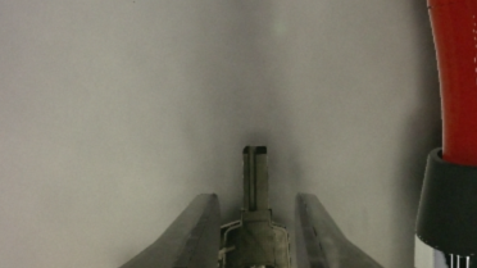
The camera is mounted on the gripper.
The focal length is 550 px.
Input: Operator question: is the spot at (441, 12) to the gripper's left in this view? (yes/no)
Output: No.
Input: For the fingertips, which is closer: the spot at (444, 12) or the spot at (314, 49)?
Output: The spot at (314, 49).
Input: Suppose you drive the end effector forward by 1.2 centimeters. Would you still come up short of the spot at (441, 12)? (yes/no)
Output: Yes.
